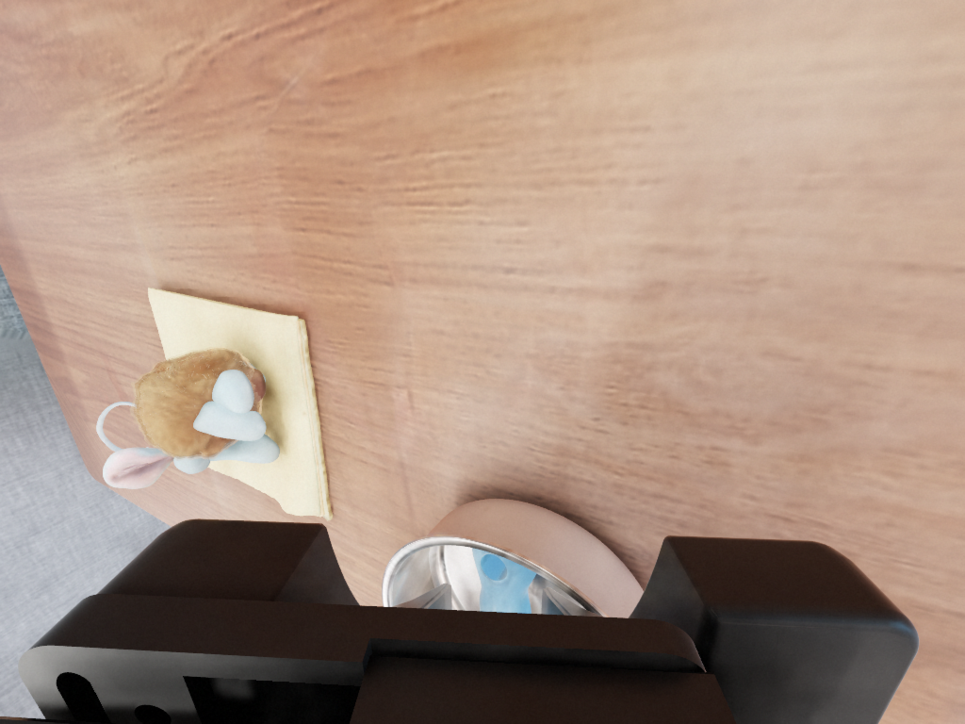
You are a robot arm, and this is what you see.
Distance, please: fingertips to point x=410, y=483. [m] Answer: Something like 0.053 metres.
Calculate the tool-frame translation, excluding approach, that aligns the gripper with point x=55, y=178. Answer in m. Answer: Shift 0.242 metres to the left and 0.144 metres up.
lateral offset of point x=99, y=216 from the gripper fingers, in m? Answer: 0.209 metres to the left, roughly.
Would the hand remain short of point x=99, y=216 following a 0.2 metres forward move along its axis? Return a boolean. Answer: false
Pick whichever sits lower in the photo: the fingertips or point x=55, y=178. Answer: The fingertips are lower in the photo.
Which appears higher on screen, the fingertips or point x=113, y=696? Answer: In the photo, the fingertips appear higher than point x=113, y=696.
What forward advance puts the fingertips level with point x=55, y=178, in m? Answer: Roughly 0.121 metres.
